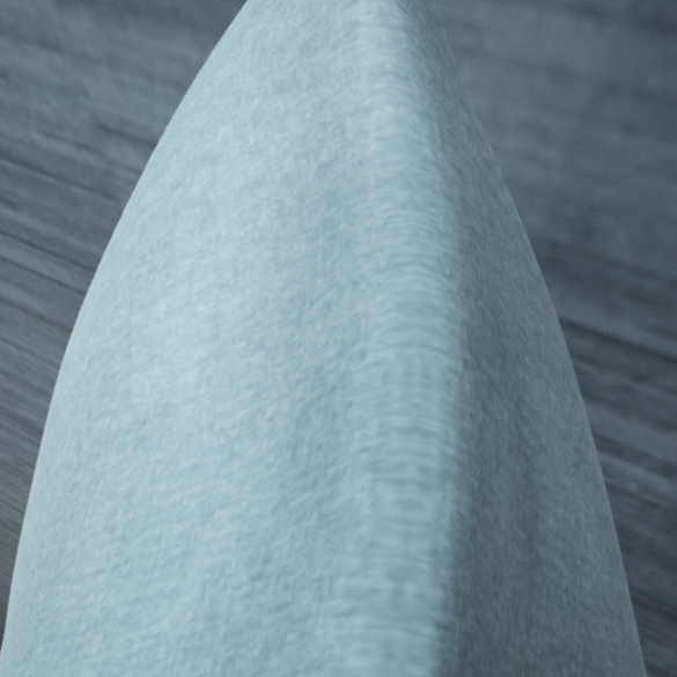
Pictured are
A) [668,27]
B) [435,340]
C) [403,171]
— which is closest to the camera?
[435,340]

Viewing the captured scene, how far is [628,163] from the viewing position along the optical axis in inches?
15.96

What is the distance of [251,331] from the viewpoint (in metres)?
0.134

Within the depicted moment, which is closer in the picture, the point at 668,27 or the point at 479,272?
the point at 479,272

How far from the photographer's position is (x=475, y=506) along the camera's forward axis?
0.098 metres

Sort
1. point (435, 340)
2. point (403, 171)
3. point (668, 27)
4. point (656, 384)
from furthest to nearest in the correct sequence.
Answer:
point (656, 384) > point (668, 27) > point (403, 171) > point (435, 340)

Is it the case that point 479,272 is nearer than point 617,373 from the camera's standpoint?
Yes

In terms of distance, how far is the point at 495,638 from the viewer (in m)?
0.100

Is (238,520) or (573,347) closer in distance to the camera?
(238,520)

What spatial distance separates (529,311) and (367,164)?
0.133ft

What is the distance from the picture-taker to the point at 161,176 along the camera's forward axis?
17.7 cm

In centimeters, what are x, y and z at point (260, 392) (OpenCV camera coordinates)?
(-1.2, 0.8, 12.4)

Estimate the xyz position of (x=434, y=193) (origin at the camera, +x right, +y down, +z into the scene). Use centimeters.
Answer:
(1.6, -2.3, 12.8)

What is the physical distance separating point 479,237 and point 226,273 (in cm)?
4.6

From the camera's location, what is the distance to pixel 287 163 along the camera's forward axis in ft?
0.483

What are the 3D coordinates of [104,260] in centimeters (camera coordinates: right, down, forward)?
(-5.4, -1.8, 18.5)

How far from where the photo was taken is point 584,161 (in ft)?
1.369

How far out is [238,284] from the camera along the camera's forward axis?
0.467 feet

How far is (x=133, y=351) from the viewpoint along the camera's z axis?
0.506 ft

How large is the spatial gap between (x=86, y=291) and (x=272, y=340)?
0.738 meters

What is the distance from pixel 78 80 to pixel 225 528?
1.807 ft

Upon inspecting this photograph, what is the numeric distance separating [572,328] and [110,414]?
0.406 meters
